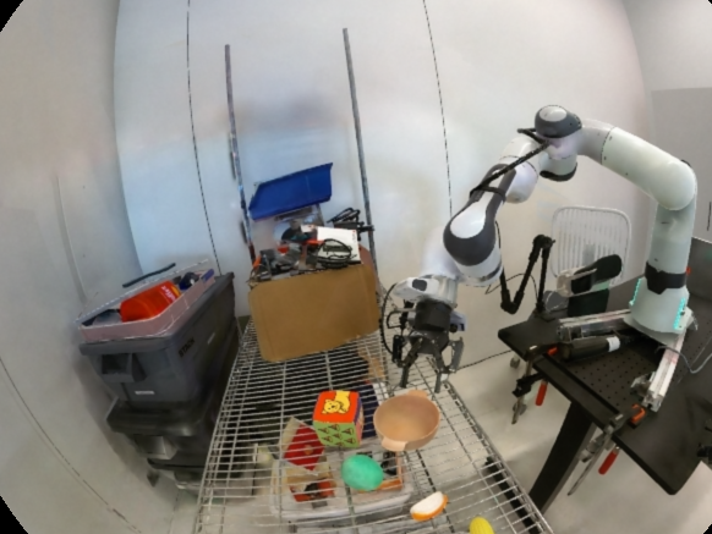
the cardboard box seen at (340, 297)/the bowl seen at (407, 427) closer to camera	The bowl.
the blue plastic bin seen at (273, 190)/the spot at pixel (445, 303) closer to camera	The spot at pixel (445, 303).
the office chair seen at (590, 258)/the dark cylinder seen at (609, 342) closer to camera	The dark cylinder.
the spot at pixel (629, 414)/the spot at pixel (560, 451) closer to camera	The spot at pixel (629, 414).
